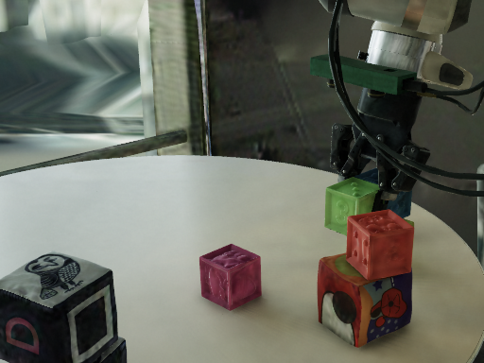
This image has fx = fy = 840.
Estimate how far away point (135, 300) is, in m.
1.045
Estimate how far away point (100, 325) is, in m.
0.761
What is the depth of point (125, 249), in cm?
118.5
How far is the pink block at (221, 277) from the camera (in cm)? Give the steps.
Real size: about 7.4 cm
Endpoints: (200, 278), (260, 276)
Size in the image = sqrt((260 - 200)^2 + (278 - 276)^2) = 60 px
Depth = focal length * real size / size in the image = 840 * 7.4 / 60 = 103.6 cm
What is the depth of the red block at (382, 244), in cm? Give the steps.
Real size: about 7.4 cm
Endpoints: (347, 244), (413, 244)
Size in the image = 413 - 347 = 66 px
Depth = focal length * real size / size in the image = 840 * 7.4 / 66 = 94.2 cm
